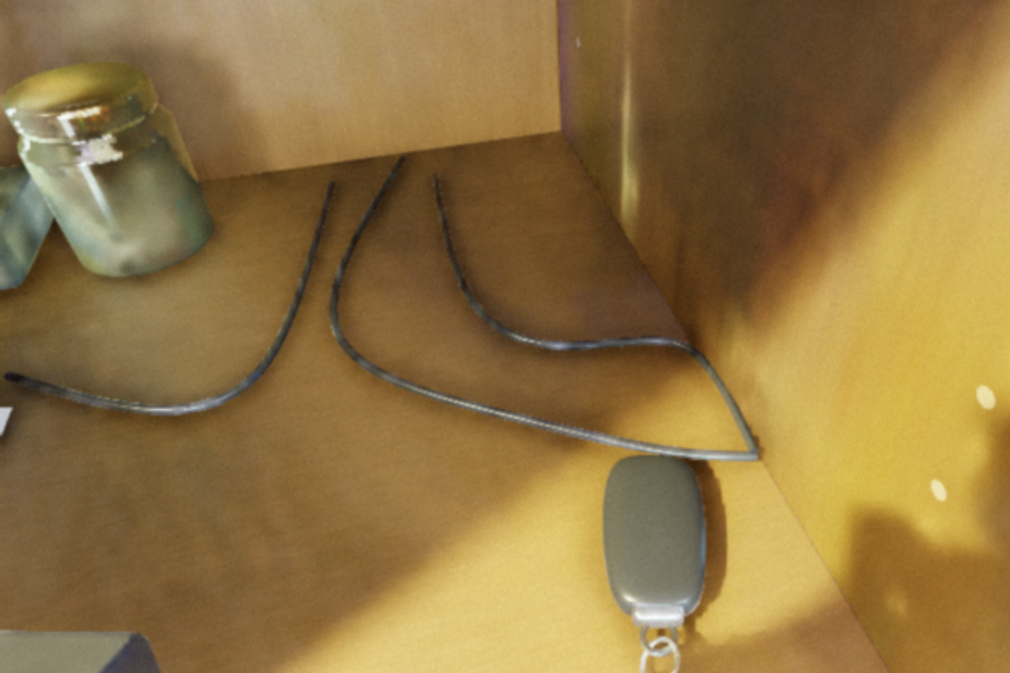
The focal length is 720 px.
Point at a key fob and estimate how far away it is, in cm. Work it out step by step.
Pixel: (637, 525)
Edge pixels: (606, 571), (705, 571)
Span in the image = 705 - 606 = 99 px
Actual span: about 3.0 cm
Depth = focal length * actual span / span in the image = 720 * 3.0 / 99 = 21.8 cm
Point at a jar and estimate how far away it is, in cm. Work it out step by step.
Pixel: (75, 151)
Edge pixels: (68, 65), (151, 273)
Span in the image = sqrt((151 - 68)^2 + (273 - 65)^2) = 224 px
Actual span: about 9.6 cm
Depth = focal length * actual span / span in the image = 720 * 9.6 / 224 = 30.9 cm
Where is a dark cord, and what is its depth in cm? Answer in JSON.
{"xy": [198, 404], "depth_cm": 27.0}
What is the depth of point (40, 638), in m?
0.05
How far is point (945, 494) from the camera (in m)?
0.17
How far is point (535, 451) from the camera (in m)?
0.26
